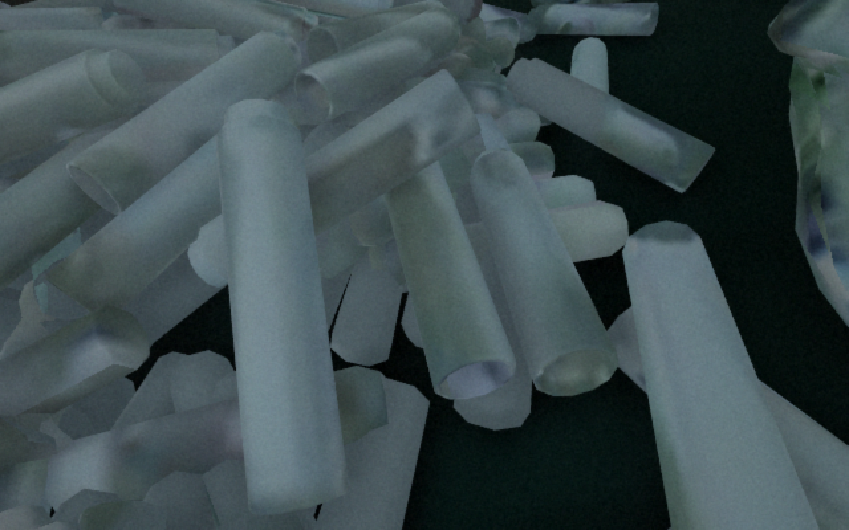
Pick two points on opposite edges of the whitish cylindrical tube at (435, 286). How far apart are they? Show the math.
Real span ≈ 1.7 cm
Edges: (409, 296), (480, 270)
Span in pixels = √((480 − 409)² + (296 − 270)²) = 76 px
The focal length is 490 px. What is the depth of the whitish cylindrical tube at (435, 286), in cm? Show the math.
Distance from the camera = focal length × real span ÷ span in pixels = 490 × 1.7 ÷ 76 = 11.0 cm
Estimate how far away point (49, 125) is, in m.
0.135
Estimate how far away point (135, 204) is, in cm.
13.1
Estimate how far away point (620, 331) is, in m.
0.119
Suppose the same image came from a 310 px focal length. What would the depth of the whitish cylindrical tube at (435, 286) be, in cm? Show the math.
Distance from the camera = focal length × real span ÷ span in pixels = 310 × 1.7 ÷ 76 = 6.9 cm
